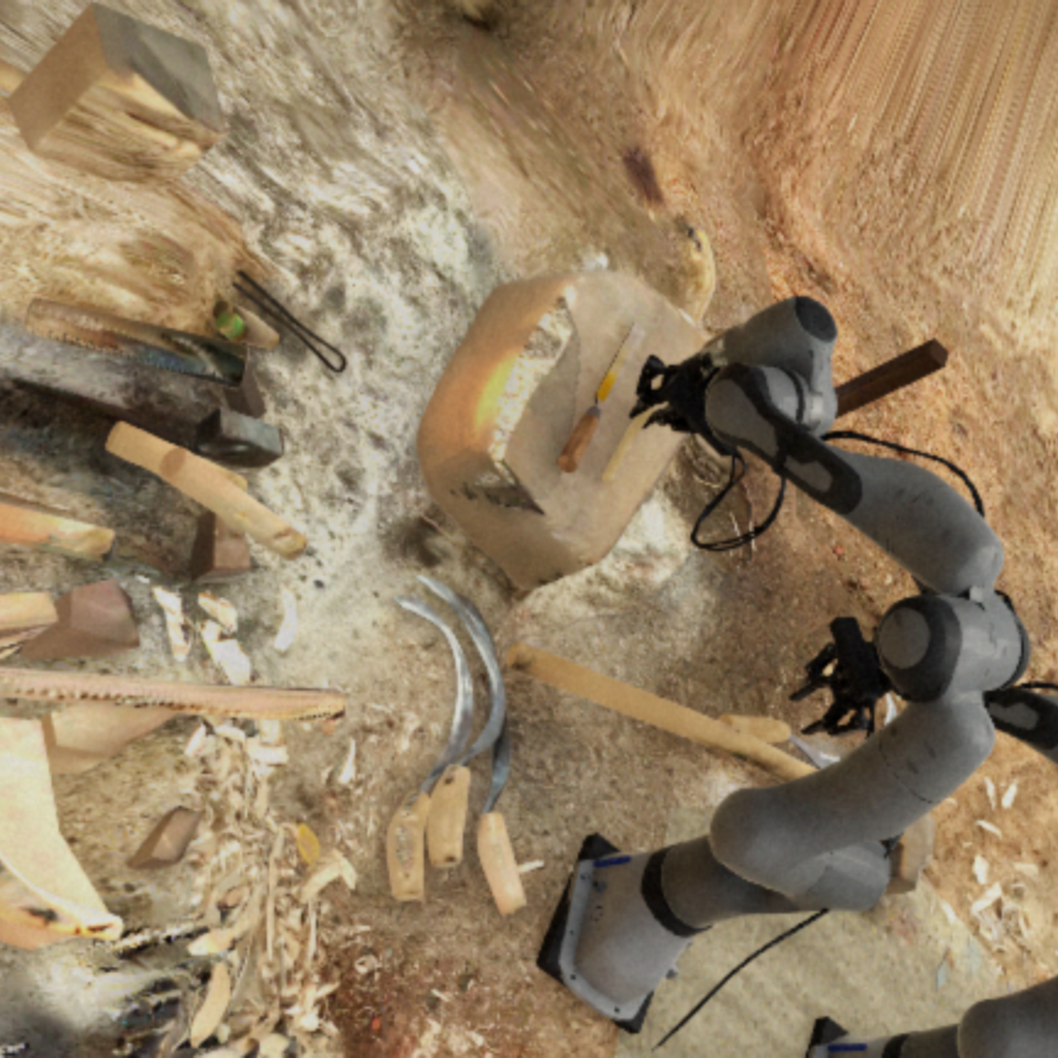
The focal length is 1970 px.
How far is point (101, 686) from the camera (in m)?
2.095
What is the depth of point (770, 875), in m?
2.324
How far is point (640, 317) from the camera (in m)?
2.804
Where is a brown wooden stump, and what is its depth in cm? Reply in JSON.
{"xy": [508, 513], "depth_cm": 259.1}
